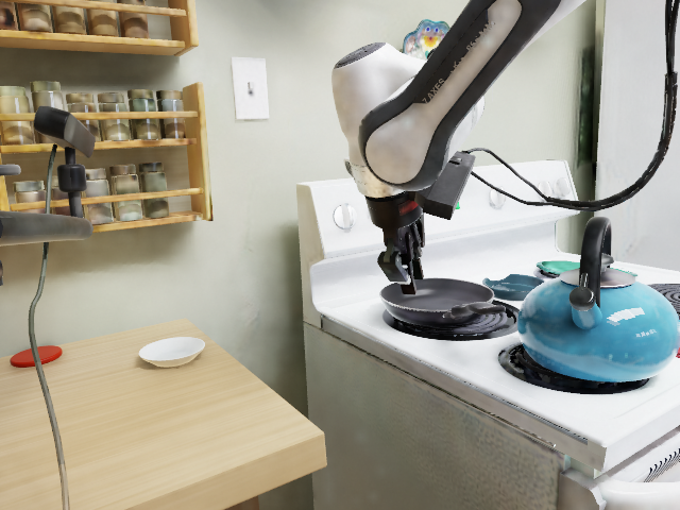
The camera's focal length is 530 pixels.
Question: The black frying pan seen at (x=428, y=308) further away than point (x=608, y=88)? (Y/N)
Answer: N

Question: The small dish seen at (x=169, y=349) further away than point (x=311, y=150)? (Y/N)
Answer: N

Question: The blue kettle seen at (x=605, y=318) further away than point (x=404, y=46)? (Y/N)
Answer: N

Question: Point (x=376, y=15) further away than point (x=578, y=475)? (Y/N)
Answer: Y

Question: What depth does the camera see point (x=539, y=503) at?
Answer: Somewhere near 24.6 inches.

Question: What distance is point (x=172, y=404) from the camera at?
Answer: I'd estimate 26.7 inches.

